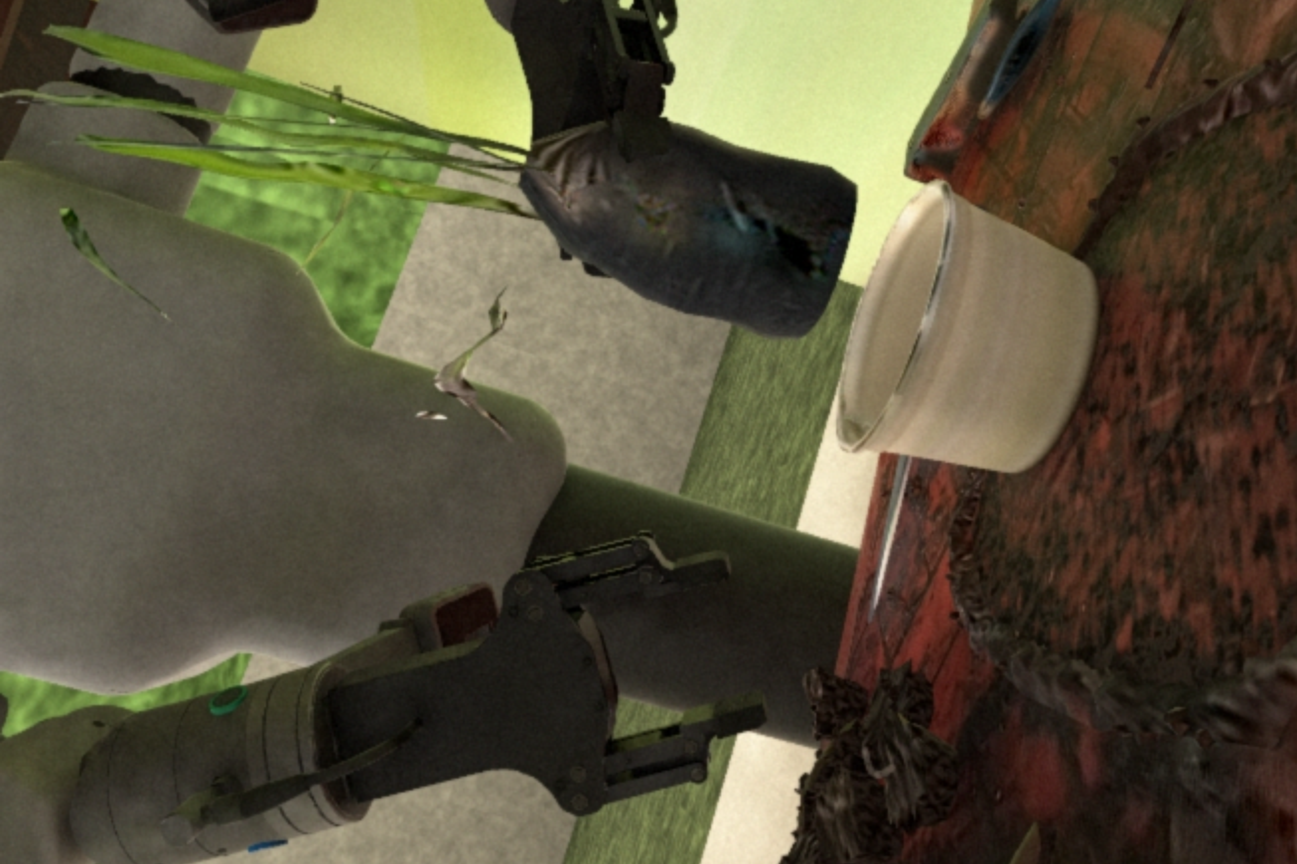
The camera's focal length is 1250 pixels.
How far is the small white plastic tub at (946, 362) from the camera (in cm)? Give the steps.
Real size: about 8.7 cm
Opposite edges: (933, 460), (1012, 224)
Size in pixels = sqrt((1012 - 933)^2 + (460 - 224)^2) = 249 px
Distance = focal length * real size / size in pixels = 1250 * 8.7 / 249 = 43.7 cm
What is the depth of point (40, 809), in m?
0.423
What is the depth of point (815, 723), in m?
0.546
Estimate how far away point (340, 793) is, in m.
0.439
